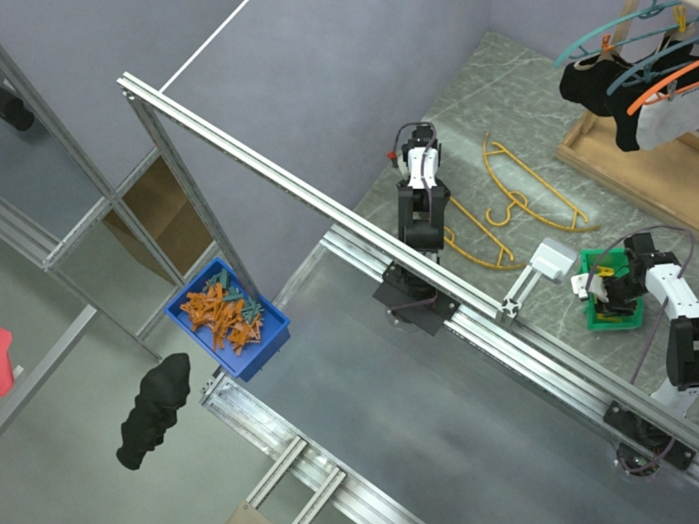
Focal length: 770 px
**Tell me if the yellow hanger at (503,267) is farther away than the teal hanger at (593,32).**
Yes.

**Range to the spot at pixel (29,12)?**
1.54m.

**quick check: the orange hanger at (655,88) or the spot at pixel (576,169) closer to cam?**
The orange hanger at (655,88).

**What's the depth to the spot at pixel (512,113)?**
2.07m.

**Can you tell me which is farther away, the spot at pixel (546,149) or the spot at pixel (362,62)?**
The spot at pixel (546,149).

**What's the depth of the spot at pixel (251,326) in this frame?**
1.80m.

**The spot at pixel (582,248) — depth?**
1.90m.

